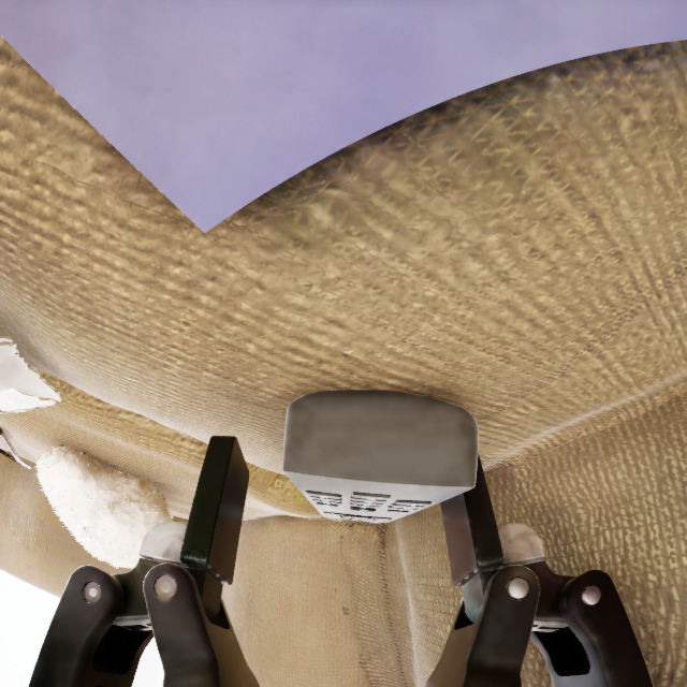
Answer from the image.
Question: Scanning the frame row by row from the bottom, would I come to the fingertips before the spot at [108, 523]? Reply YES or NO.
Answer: NO

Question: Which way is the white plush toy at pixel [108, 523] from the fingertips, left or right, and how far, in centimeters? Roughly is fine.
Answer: 16 centimeters left

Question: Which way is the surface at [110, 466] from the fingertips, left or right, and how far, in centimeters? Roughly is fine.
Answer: 19 centimeters left

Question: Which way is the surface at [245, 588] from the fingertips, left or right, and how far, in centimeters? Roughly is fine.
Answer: 10 centimeters left

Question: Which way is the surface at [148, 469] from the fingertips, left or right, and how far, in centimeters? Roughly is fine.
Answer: 15 centimeters left

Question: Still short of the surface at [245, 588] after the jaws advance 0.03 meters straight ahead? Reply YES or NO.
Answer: NO

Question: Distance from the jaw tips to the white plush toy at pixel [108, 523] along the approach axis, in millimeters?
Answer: Approx. 5 millimeters

